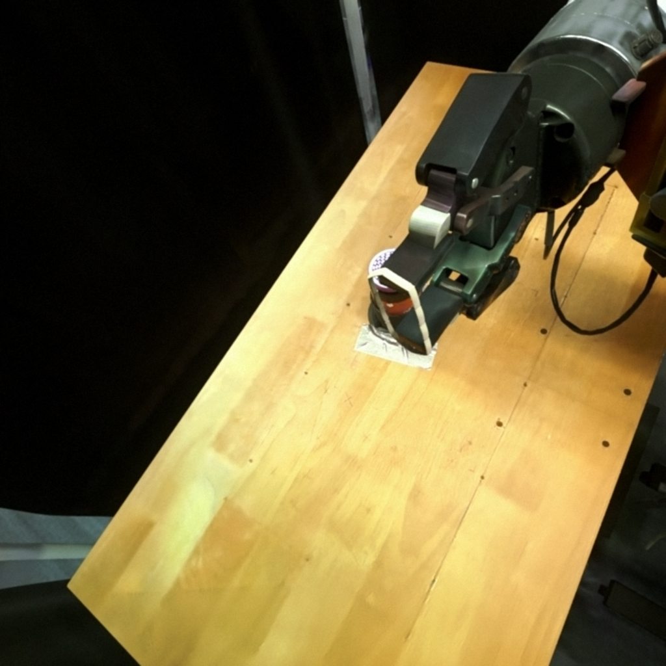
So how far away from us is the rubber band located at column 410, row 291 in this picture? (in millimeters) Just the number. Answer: 188
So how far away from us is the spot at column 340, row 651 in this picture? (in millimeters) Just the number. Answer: 526
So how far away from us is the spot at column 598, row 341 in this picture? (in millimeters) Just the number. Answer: 613
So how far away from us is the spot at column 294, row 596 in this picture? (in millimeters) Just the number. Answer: 562
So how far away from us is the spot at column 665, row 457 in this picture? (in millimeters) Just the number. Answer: 1267
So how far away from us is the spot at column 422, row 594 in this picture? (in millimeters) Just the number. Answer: 532
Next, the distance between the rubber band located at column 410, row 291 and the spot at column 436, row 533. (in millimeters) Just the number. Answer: 475
